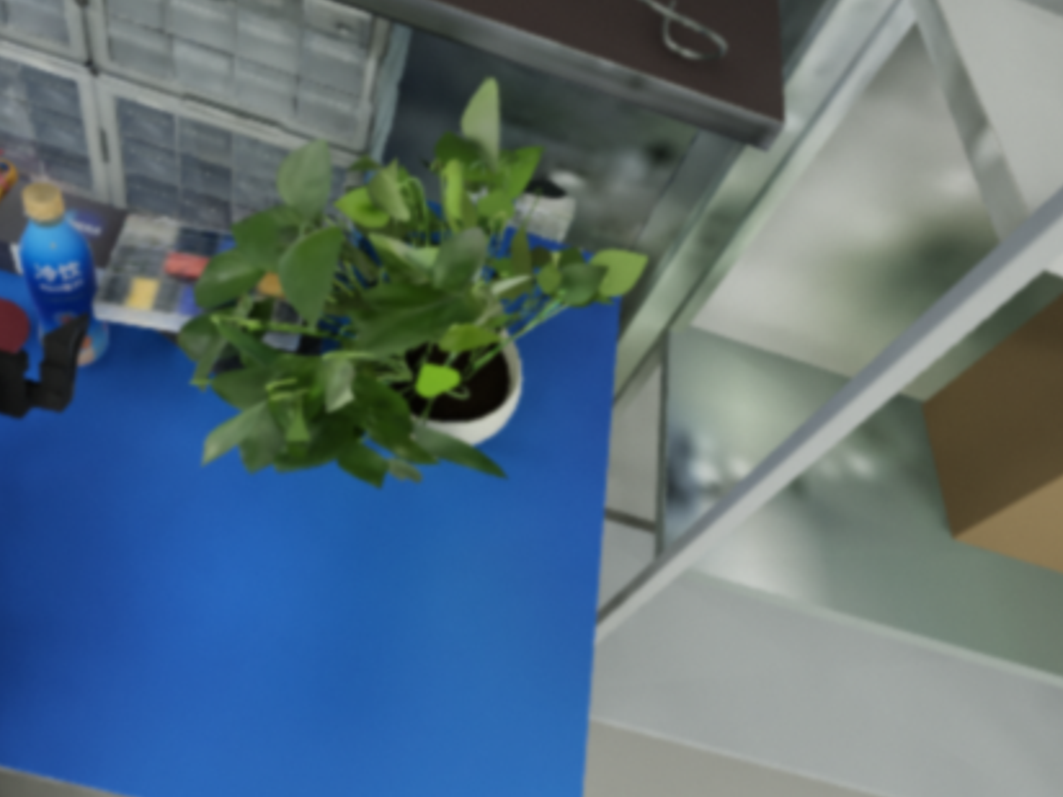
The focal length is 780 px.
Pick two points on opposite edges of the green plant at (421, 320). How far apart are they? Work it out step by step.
Real size ≈ 31.3 cm
Endpoints: (258, 214), (520, 385)
Apparent size = √((520 − 258)² + (385 − 214)²) = 313 px
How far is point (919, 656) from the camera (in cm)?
162.3
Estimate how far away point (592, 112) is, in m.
0.948
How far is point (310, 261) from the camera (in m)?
0.632
